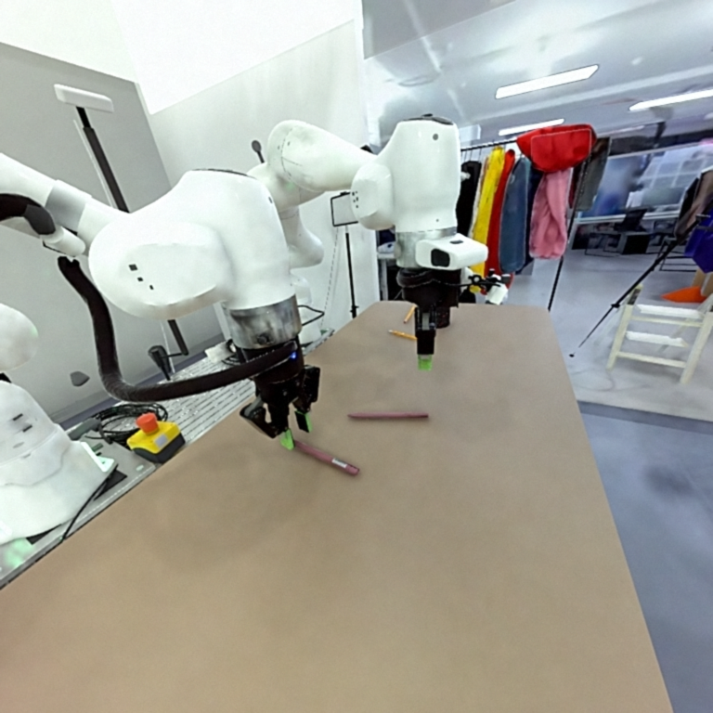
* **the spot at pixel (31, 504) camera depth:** 0.467 metres
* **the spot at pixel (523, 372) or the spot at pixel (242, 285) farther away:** the spot at pixel (523, 372)
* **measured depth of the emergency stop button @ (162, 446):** 0.624 metres
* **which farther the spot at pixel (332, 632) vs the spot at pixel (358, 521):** the spot at pixel (358, 521)
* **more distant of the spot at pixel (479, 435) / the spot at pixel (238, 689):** the spot at pixel (479, 435)
